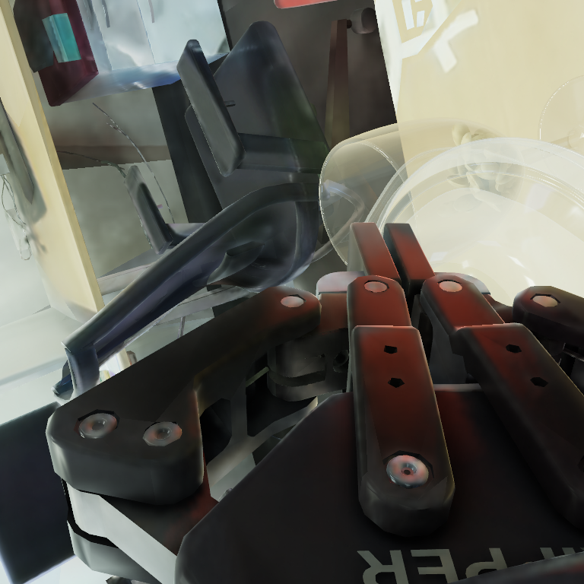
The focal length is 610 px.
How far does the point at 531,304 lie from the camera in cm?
12.2

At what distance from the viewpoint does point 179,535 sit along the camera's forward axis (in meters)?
0.082

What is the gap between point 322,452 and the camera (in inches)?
3.49

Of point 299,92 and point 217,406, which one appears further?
point 299,92

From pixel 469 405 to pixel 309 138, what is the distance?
1.291 metres

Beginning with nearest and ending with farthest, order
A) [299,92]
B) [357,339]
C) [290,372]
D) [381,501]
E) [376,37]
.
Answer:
[381,501], [357,339], [290,372], [299,92], [376,37]

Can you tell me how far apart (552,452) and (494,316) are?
0.041 m

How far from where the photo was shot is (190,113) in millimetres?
1658

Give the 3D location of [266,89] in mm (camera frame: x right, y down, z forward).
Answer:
(-58, -458, 1370)

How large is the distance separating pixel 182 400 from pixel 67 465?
0.73 inches

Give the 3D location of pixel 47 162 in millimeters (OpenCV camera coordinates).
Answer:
(-713, -378, 1769)

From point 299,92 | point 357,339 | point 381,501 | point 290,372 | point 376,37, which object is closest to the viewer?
point 381,501

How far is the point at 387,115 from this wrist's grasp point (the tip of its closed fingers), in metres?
1.552

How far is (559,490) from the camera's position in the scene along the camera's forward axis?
0.253ft

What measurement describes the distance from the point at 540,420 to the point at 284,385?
5.5 centimetres

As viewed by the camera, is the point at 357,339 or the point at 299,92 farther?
the point at 299,92

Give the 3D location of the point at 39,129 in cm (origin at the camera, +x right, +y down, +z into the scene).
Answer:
(-71.7, -46.2, 172.5)

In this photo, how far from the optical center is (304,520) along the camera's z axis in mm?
78

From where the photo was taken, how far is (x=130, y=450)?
84 mm

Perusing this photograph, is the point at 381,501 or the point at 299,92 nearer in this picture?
the point at 381,501

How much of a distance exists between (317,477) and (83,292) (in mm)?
1963

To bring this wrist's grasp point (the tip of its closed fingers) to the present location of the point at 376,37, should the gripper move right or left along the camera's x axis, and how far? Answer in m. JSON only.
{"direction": "right", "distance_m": 0.195}

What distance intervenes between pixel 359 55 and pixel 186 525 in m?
1.716

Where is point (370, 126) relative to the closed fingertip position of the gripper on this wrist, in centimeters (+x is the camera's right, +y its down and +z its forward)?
(19.7, -45.4, 153.1)

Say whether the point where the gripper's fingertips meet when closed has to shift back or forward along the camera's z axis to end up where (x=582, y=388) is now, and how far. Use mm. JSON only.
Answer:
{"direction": "back", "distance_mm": 46}

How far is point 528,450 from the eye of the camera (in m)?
0.084

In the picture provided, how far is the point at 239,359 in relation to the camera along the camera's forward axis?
0.353 ft
